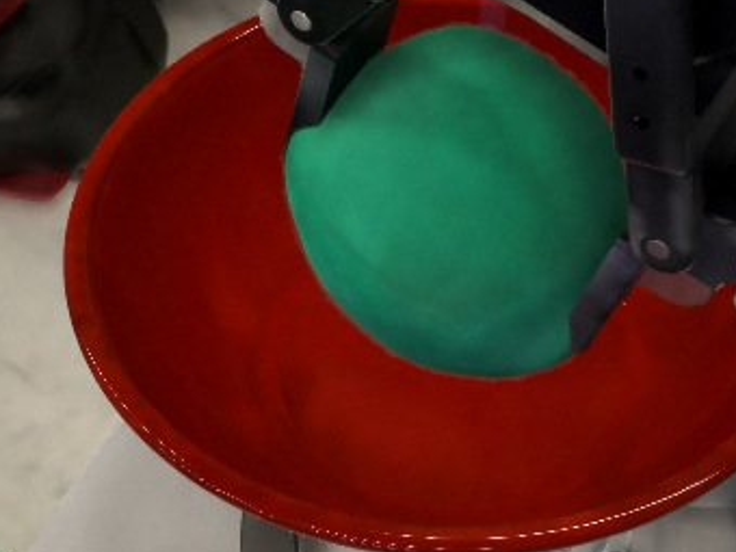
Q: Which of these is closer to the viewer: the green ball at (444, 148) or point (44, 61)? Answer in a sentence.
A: Of the green ball at (444, 148) and point (44, 61), the shallower in depth is the green ball at (444, 148).
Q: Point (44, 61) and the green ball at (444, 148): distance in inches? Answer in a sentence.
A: The Euclidean distance from point (44, 61) to the green ball at (444, 148) measures 33.1 in.
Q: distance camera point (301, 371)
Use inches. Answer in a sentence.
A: In this image, the depth of point (301, 371) is roughly 12.6 in.
